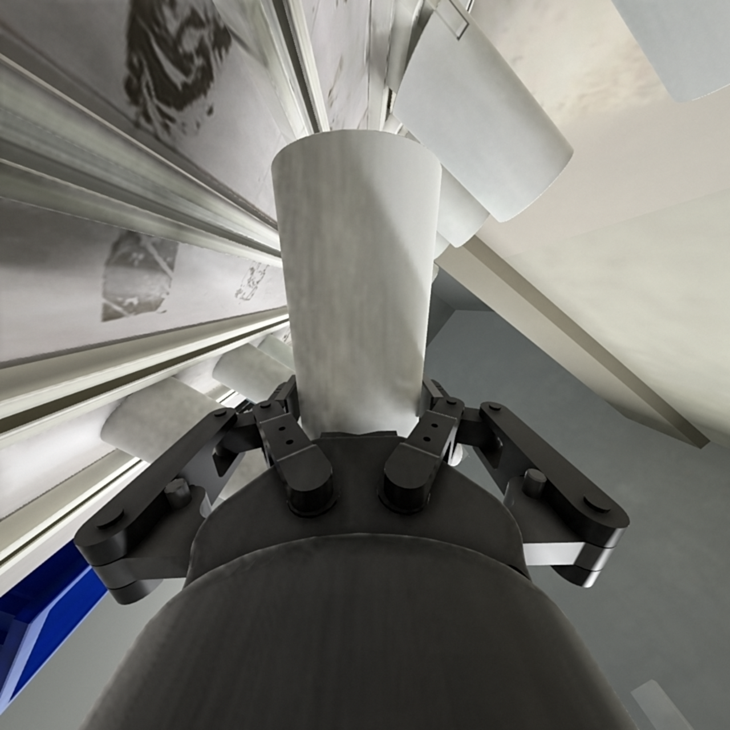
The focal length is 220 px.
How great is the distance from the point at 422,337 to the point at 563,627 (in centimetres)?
9.3

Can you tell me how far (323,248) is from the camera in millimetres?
81

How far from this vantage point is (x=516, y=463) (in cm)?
7.9

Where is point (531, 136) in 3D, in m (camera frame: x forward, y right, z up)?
(0.194, 0.147, 0.202)

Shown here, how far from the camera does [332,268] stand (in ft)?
0.270

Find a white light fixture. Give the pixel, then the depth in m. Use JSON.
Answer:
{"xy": [485, 136], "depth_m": 0.197}

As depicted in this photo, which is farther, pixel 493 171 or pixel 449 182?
pixel 449 182

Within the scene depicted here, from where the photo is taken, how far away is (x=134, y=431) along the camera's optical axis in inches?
7.53

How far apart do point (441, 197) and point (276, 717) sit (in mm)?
430

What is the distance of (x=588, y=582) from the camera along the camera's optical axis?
0.196 feet

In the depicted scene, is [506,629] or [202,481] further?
[202,481]

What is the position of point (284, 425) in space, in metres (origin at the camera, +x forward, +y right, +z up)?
(0.083, -0.030, -0.023)

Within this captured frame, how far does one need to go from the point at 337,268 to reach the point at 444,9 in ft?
0.841

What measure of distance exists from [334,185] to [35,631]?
30.84 inches

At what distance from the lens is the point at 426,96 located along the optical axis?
0.191 m

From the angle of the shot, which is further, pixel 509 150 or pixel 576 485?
pixel 509 150

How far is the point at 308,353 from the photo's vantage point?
0.329 ft

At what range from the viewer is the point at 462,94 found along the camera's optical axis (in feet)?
0.606
